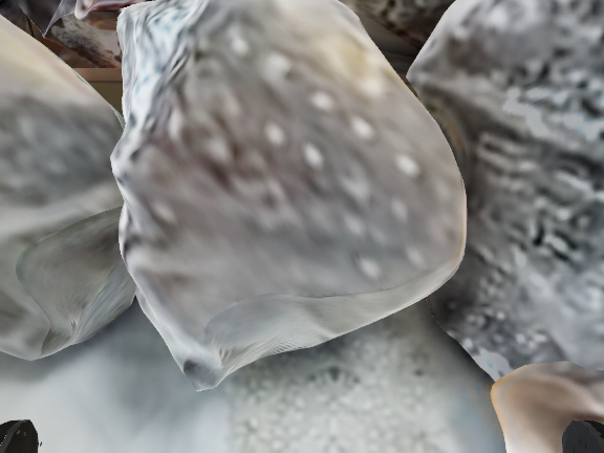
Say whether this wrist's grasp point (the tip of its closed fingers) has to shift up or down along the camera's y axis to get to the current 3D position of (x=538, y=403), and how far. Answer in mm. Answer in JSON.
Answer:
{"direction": "down", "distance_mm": 34}

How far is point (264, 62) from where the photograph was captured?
108 mm

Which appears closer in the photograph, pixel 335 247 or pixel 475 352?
pixel 335 247

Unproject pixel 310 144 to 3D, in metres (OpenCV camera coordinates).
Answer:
(0.002, -0.017, 0.116)

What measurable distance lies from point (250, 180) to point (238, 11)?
0.034 m

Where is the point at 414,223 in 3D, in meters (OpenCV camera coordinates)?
(0.026, -0.001, 0.133)

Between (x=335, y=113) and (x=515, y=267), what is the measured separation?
86 millimetres

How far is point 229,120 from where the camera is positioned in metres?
0.112

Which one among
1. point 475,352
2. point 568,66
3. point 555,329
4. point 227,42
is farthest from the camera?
point 475,352

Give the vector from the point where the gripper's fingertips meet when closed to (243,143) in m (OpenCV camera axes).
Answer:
(-0.011, -0.039, 0.002)

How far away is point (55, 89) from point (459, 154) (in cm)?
11.0

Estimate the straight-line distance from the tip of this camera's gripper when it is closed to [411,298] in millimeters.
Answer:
64

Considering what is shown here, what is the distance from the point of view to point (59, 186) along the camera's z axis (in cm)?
16.2

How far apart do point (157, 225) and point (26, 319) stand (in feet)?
0.338

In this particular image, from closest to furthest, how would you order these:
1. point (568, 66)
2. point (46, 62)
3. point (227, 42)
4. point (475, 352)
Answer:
point (227, 42) → point (568, 66) → point (46, 62) → point (475, 352)

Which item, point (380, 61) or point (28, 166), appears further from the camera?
point (28, 166)

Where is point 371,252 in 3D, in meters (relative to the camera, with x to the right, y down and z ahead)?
(0.017, 0.006, 0.140)

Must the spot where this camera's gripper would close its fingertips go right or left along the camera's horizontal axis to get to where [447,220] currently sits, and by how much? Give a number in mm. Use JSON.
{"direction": "right", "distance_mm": 35}

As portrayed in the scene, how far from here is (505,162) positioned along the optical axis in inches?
5.92

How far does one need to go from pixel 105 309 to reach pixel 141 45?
0.135 metres

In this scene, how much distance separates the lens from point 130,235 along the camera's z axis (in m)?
0.130

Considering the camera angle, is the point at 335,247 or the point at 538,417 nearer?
the point at 335,247

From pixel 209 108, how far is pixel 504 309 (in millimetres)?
135

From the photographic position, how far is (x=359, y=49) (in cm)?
11.6

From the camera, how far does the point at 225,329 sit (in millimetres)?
154

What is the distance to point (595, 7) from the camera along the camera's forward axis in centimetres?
12.1

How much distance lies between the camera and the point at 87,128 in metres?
0.151
